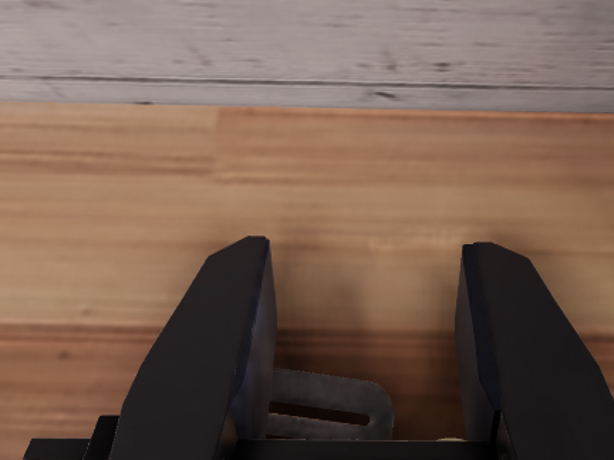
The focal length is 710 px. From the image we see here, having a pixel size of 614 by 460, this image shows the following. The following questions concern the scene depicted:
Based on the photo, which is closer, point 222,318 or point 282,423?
point 222,318

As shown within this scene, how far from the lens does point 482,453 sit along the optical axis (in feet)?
0.35

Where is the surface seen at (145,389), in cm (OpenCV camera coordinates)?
(-2.3, 2.3, 10.8)

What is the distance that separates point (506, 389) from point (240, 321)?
4.3cm

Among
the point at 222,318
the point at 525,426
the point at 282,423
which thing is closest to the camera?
the point at 525,426

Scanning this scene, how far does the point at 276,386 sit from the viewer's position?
145 millimetres

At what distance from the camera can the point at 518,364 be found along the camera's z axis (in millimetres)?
106

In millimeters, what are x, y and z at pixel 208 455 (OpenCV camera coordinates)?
(-13, 30, 100)

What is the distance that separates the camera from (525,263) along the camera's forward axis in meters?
0.13

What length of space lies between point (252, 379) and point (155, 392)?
0.01 meters

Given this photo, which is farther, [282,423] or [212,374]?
[282,423]

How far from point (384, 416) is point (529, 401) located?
0.05 meters

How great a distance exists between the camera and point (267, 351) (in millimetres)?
133

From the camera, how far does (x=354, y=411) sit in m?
0.14

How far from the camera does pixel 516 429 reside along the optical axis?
0.10 m

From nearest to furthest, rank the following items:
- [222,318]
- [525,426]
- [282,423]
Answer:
[525,426] < [222,318] < [282,423]

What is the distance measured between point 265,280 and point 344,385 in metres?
0.03

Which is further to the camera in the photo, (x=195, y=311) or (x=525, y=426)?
(x=195, y=311)

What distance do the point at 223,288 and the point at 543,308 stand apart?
0.176 feet

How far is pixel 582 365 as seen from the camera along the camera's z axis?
105mm

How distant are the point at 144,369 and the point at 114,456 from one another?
0.55 inches

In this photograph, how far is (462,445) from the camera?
107 millimetres

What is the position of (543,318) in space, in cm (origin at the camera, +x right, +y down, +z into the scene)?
(3.8, 1.5, 11.4)
